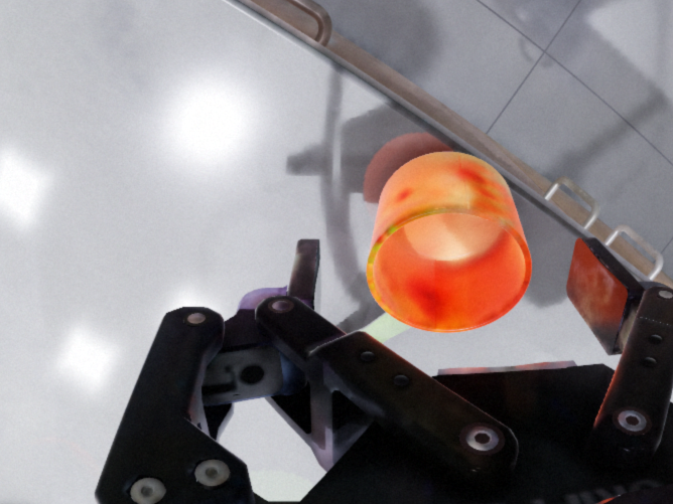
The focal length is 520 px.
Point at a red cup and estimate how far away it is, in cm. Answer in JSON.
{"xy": [457, 201], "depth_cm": 16.1}
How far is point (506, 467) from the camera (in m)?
0.066
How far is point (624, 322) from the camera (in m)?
0.126
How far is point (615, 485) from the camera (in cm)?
6.6
